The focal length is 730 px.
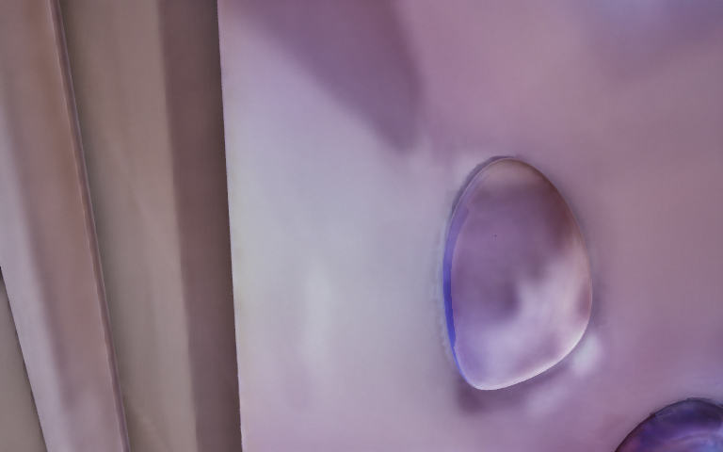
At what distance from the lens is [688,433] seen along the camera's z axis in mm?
162

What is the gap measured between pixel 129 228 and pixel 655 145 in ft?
0.36

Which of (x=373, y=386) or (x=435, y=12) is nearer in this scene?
(x=435, y=12)

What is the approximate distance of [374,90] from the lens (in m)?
0.13

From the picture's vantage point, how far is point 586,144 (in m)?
0.13

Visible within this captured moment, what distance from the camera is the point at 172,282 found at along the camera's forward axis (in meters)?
0.17

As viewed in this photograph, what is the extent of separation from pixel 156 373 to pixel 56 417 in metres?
0.03

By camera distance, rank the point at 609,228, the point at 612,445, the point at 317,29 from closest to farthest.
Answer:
the point at 317,29, the point at 609,228, the point at 612,445

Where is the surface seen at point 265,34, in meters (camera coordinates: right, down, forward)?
(-0.016, -0.032, 0.121)

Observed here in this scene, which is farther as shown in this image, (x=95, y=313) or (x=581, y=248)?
(x=95, y=313)

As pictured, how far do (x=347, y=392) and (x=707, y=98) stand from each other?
0.299ft

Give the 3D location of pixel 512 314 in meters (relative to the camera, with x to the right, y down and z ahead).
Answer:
(0.029, 0.017, 0.140)

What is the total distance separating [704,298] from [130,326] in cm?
12.8

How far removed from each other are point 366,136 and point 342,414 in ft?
0.21

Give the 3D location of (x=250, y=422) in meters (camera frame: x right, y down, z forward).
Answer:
(-0.024, 0.042, 0.156)

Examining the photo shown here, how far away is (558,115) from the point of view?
0.431ft

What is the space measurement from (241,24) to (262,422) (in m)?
0.08

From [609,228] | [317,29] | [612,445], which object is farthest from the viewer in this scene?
[612,445]

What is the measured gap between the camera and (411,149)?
13.2cm

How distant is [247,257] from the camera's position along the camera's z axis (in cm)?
13.9

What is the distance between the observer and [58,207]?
149mm

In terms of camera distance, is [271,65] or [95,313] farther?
[95,313]

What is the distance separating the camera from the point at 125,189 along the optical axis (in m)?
0.16
